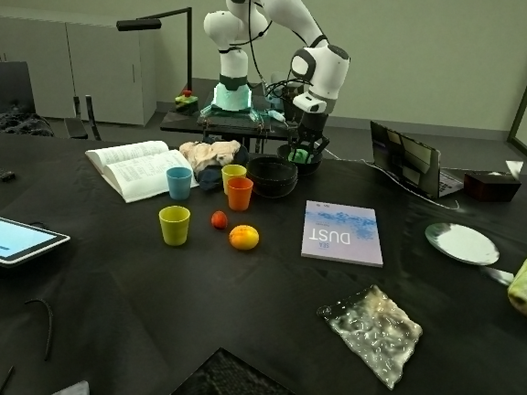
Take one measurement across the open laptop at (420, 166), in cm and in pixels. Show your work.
Actual span: about 35.8 cm
Edges: (371, 139), (461, 189)
Span in pixels = sqrt((461 - 371)^2 + (189 - 139)^2) = 103 px
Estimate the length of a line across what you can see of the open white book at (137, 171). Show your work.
Actual span: about 27.6 cm
Edges: (103, 177), (189, 164)
Span in pixels = sqrt((189 - 103)^2 + (177 - 164)^2) = 87 px
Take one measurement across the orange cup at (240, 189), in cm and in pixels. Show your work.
Actual span: about 10.5 cm
Edges: (240, 177), (240, 211)
Span in pixels = 211 - 177 = 34 px
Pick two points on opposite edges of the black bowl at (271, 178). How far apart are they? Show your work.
Actual span: about 16.7 cm
Edges: (246, 168), (297, 173)
Span in pixels = sqrt((297 - 246)^2 + (173 - 168)^2) = 51 px
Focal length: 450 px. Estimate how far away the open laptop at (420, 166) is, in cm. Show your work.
Distance = focal length * actual span / span in pixels = 450 * 35.8 / 103 = 156.4 cm
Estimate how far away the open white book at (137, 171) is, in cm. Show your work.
Distance = focal length * actual span / span in pixels = 450 * 27.6 / 87 = 142.8 cm
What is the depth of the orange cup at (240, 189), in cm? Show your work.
Distance = focal length * actual span / span in pixels = 450 * 10.5 / 34 = 139.0 cm
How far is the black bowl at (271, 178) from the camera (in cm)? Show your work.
Distance = focal length * actual span / span in pixels = 450 * 16.7 / 51 = 147.4 cm
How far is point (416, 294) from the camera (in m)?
1.082
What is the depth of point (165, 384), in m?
0.807
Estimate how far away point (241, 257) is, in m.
1.149
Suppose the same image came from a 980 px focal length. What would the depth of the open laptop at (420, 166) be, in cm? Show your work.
Distance = focal length * actual span / span in pixels = 980 * 35.8 / 103 = 340.6 cm
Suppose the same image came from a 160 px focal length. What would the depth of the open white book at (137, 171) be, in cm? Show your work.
Distance = focal length * actual span / span in pixels = 160 * 27.6 / 87 = 50.8 cm
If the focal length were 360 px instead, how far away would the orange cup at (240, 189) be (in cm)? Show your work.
Distance = focal length * actual span / span in pixels = 360 * 10.5 / 34 = 111.2 cm
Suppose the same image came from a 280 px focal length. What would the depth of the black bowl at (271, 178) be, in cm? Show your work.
Distance = focal length * actual span / span in pixels = 280 * 16.7 / 51 = 91.7 cm
